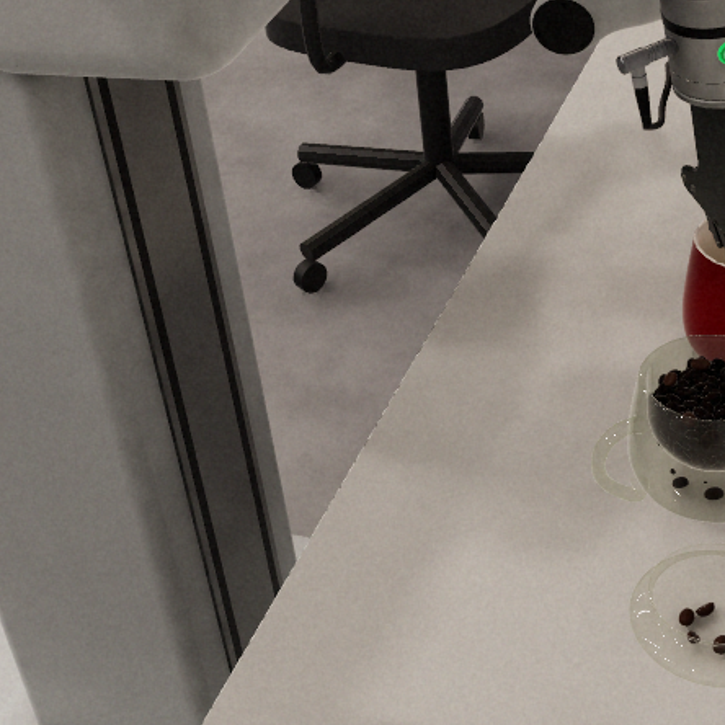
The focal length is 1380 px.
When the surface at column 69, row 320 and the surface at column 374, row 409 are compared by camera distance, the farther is the surface at column 374, row 409.
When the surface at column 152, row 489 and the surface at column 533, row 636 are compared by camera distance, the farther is the surface at column 152, row 489.
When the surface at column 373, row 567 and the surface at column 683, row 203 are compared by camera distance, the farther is the surface at column 683, row 203.
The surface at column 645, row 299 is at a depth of 99.4 centimetres.
